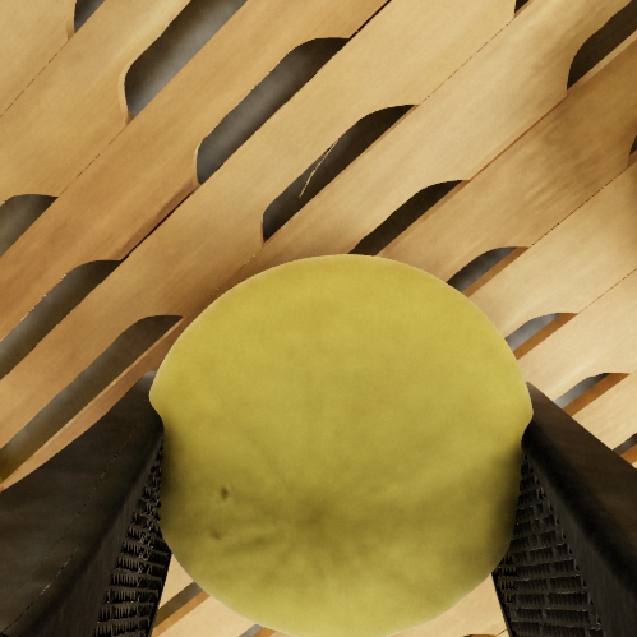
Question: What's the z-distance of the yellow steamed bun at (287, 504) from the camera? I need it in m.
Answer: 0.094 meters from the camera.

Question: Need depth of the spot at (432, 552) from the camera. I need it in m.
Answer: It's about 0.099 meters away.

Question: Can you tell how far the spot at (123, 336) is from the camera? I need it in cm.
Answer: 16.0 centimeters or so.

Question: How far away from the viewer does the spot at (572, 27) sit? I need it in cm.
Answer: The depth is 11.5 centimeters.

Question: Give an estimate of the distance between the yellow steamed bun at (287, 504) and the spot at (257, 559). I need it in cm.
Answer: My estimate is 1.0 centimeters.

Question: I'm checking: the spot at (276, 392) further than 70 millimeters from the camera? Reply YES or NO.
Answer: YES

